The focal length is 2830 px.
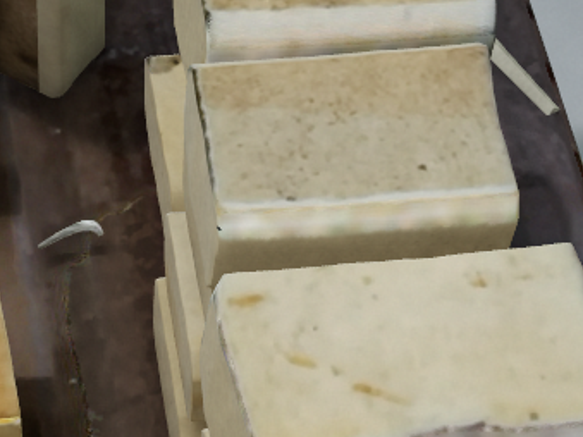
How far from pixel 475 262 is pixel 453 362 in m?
0.051

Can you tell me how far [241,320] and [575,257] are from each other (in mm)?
138

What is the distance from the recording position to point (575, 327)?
3.613 ft

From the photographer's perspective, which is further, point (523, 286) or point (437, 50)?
point (437, 50)

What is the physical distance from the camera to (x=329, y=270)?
43.84 inches

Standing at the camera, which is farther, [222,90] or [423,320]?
[222,90]

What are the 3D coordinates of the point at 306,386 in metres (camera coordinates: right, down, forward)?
(0.006, 0.064, 1.076)

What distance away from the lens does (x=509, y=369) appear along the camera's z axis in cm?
108.6

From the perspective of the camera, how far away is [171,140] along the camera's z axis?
1286 millimetres

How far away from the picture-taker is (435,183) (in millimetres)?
1146

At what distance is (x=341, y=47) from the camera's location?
1.210 metres

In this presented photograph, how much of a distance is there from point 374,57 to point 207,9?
75 mm

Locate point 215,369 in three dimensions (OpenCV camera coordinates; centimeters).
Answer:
(-3.0, 5.9, 110.4)

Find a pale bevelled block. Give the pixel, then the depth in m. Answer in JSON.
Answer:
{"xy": [497, 343], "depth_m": 1.094}

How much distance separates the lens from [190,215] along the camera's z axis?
1.236 metres

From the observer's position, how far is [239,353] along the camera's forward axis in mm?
1085

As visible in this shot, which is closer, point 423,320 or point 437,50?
point 423,320

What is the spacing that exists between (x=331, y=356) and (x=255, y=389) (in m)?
0.033
